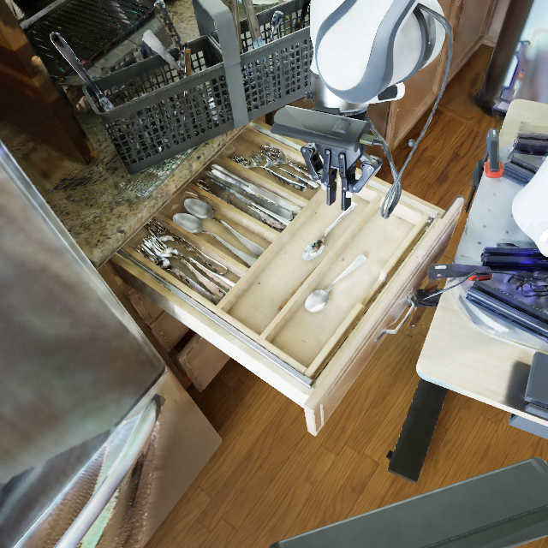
Q1. The dark grey cutlery basket at (224, 68) to the silver spoon at (315, 303), how far?
A1. 17.1 in

Q2. Can you tell me which is farther away, the dark grey cutlery basket at (224, 68) or the table knife at (282, 203)?
A2. the table knife

Q3. Judging from the image, how far is the table knife at (282, 203) from pixel (290, 163)?
A3. 4.0 in

Q4. checking depth order, pixel (43, 354) or the silver spoon at (315, 303) nearer the camera?
A4. pixel (43, 354)

